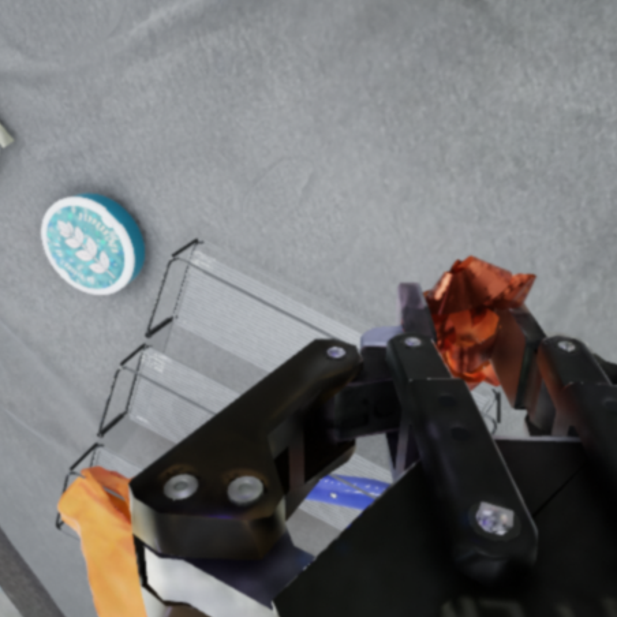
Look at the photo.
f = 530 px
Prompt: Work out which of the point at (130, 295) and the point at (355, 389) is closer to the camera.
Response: the point at (355, 389)

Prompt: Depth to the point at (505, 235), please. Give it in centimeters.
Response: 32.9 cm

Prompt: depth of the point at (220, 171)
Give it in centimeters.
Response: 37.5 cm

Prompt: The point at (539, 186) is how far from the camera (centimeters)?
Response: 31.1 cm

